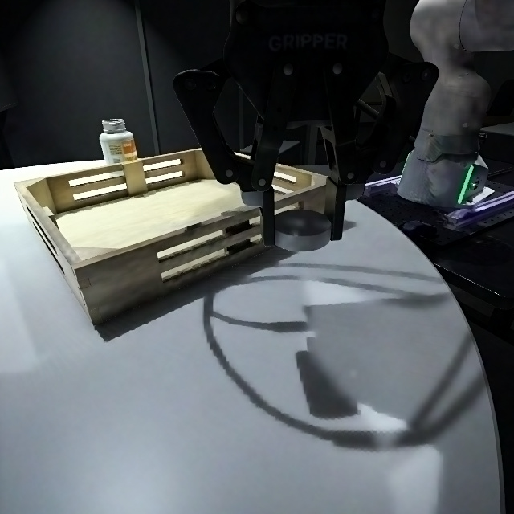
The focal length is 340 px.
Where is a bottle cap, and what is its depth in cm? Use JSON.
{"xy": [316, 237], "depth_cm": 21.0}
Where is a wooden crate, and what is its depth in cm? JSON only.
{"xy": [94, 244], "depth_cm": 38.6}
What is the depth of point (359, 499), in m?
0.16
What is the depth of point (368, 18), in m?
0.17
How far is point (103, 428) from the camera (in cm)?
19.3
